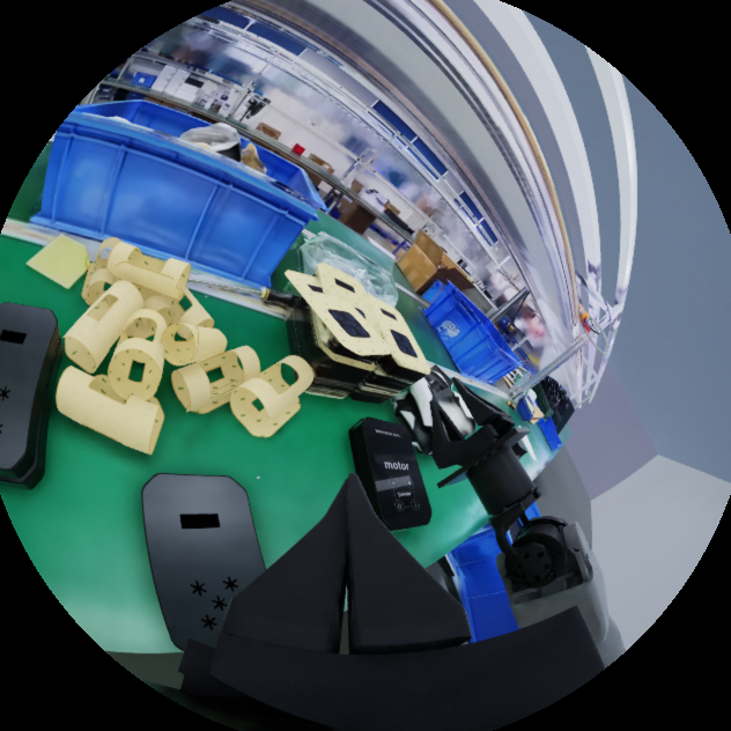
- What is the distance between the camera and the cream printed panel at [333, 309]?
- 291 millimeters
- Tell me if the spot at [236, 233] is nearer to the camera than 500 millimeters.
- yes
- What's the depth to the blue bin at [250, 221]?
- 327 millimeters
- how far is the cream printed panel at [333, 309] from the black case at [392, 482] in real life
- 210 millimeters
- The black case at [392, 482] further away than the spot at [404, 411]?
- no
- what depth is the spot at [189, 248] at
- 311 millimeters
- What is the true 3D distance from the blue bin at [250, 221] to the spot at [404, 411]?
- 380 millimeters
